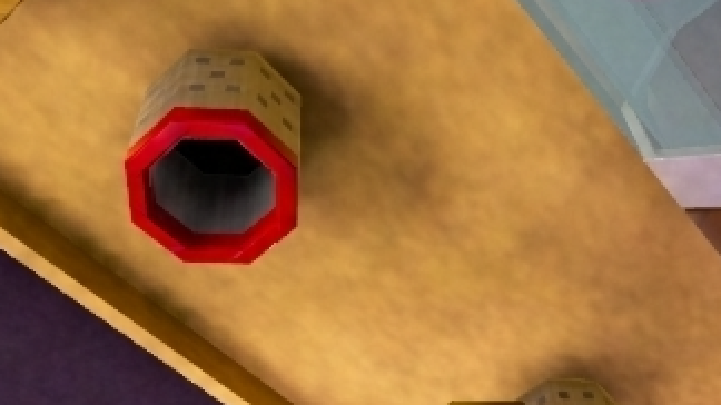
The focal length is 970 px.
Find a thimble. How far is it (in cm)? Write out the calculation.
Location: (241, 170)
Endpoints: (212, 49), (212, 262)
Span in the image = 262 - 49 = 213 px
Physical span ≈ 2.5 cm
Distance from the camera = focal length * physical span / span in the image = 970 * 2.5 / 213 = 11.4 cm
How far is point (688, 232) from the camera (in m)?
0.144
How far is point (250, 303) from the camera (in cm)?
14.8
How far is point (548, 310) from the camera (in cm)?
15.2
